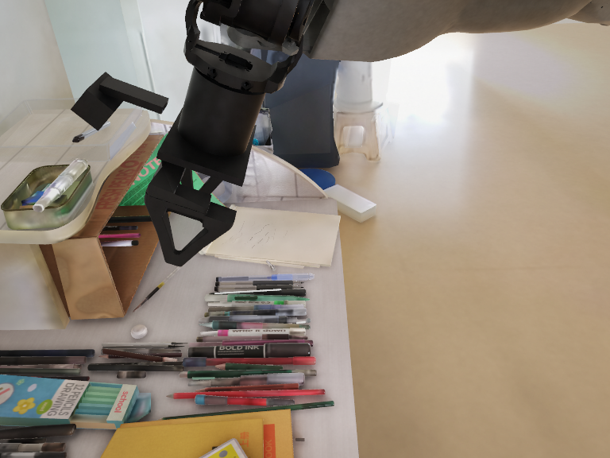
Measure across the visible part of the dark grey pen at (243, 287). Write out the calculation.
True size: about 11.5 cm
Opposite edges: (213, 289), (297, 286)
Size in pixels = sqrt((297 - 213)^2 + (289 - 286)^2) = 84 px
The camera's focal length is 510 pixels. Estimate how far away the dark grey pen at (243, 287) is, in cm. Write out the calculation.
Depth = focal length * true size / size in pixels = 510 * 11.5 / 84 = 69.8 cm
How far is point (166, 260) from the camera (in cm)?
42.3
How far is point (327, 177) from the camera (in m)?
2.39
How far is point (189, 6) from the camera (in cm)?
36.4
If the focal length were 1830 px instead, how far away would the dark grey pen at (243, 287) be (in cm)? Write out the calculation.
Depth = focal length * true size / size in pixels = 1830 * 11.5 / 84 = 250.5 cm
